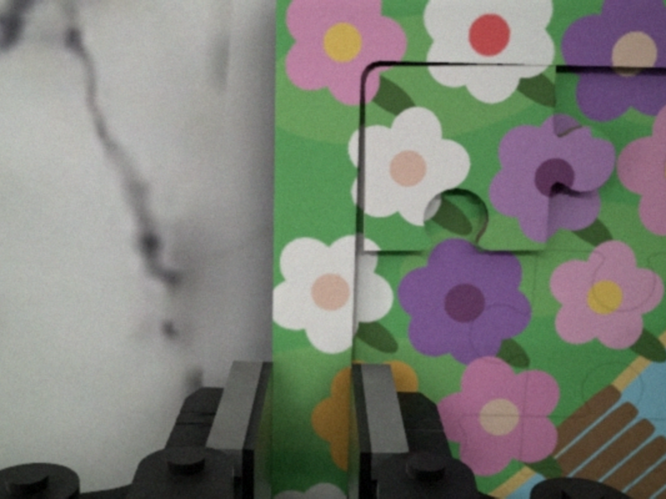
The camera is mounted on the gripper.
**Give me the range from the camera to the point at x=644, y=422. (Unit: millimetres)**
163 mm

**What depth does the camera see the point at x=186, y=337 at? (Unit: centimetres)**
17.4 cm

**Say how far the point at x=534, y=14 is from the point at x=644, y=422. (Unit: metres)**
0.073 m

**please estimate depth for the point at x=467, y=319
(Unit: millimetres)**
159 mm

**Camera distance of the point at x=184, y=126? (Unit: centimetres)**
16.5 cm

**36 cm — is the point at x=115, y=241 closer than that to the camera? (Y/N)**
Y

